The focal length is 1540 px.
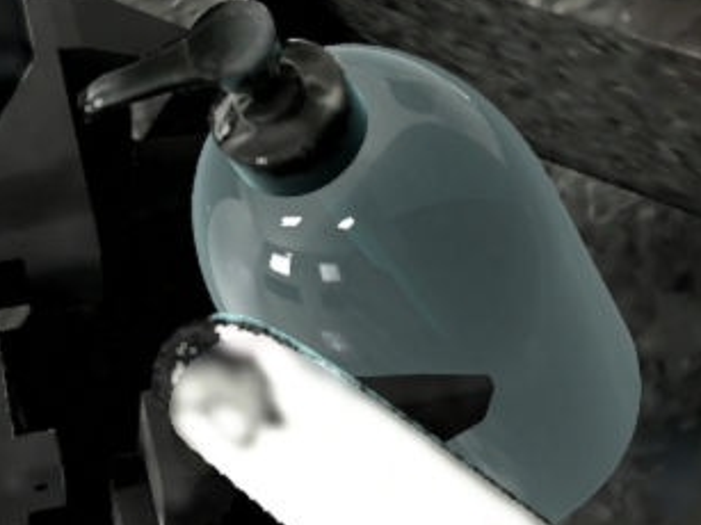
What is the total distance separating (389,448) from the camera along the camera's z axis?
168mm

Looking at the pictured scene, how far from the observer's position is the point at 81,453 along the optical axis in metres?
0.322

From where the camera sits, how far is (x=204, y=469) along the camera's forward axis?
0.888 ft

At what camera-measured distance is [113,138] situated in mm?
348

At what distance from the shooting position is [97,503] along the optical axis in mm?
318

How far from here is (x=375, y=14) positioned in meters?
0.556

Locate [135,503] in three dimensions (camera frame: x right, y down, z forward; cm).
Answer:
(-4.0, 4.4, 28.8)

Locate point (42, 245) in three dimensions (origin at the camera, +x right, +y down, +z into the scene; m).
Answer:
(-0.058, -0.003, 0.293)

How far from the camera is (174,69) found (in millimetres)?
274

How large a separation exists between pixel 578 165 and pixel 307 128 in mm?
309

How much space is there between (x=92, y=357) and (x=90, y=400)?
0.42 inches

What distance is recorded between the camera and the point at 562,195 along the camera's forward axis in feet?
1.881

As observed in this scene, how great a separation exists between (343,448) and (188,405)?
0.026m

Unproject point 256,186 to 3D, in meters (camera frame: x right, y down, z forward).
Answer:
(-0.018, -0.015, 0.295)

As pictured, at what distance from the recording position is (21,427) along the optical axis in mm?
342

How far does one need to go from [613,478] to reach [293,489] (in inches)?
14.35

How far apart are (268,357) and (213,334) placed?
0.013 m
